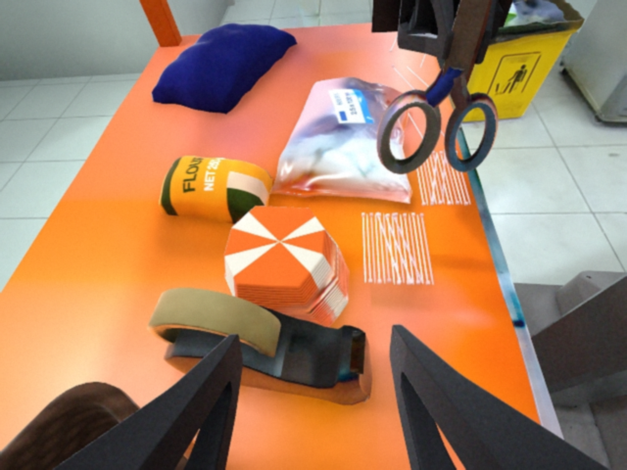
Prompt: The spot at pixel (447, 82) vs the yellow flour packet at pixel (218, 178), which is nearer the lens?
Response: The spot at pixel (447, 82).

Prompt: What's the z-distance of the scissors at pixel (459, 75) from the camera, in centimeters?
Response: 19.4 cm.

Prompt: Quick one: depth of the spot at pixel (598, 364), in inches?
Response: 20.7 in.

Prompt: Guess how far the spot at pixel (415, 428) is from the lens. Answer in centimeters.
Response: 8.9 cm.

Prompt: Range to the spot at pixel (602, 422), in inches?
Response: 27.7 in.

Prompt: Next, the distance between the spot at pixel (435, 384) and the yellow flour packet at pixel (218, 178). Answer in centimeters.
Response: 38.0 cm.

